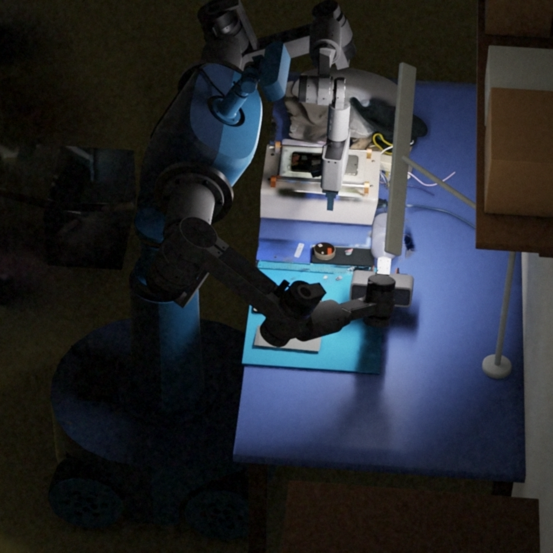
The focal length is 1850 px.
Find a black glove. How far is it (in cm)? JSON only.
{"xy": [385, 123], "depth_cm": 456.1}
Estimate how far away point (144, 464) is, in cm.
440.4
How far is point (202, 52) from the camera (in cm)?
422.7
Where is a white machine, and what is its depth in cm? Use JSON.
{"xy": [282, 184], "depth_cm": 435.8}
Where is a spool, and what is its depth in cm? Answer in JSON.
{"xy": [321, 248], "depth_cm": 430.0}
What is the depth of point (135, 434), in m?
4.472
